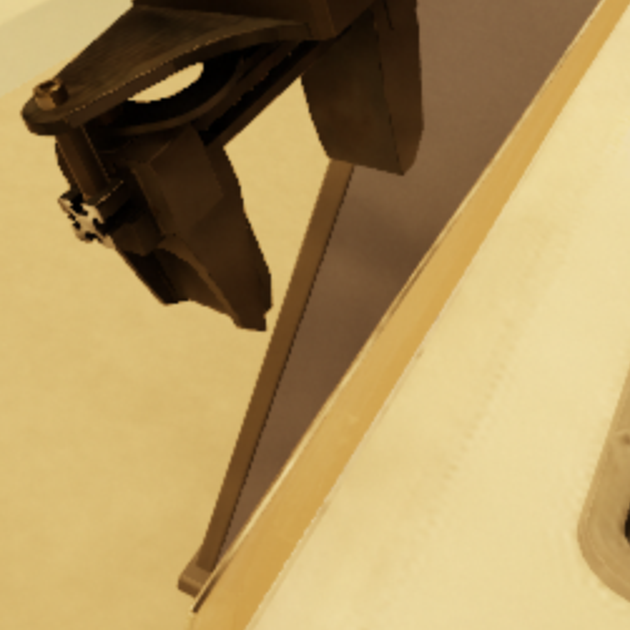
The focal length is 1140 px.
1. Is the surface at x=601, y=596 or the surface at x=565, y=382 the nearer one?
Of the surface at x=601, y=596 and the surface at x=565, y=382, the shallower in depth is the surface at x=601, y=596.
2. Is the surface at x=560, y=184 or the surface at x=518, y=3 the nearer one?
Of the surface at x=560, y=184 and the surface at x=518, y=3, the shallower in depth is the surface at x=560, y=184.
3. Is the surface at x=48, y=114 or the surface at x=48, y=320 the nearer one?
Of the surface at x=48, y=114 and the surface at x=48, y=320, the shallower in depth is the surface at x=48, y=114.
